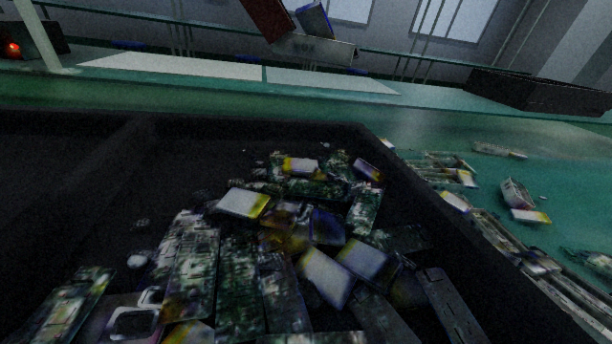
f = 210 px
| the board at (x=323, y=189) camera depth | 15.2 centimeters |
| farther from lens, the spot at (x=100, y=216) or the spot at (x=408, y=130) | the spot at (x=408, y=130) |
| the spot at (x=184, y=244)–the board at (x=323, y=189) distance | 8.9 centimeters |
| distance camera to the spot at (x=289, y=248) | 11.9 centimeters |
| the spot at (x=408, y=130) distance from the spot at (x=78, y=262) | 51.9 centimeters |
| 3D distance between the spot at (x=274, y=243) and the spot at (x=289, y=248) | 1.0 centimeters |
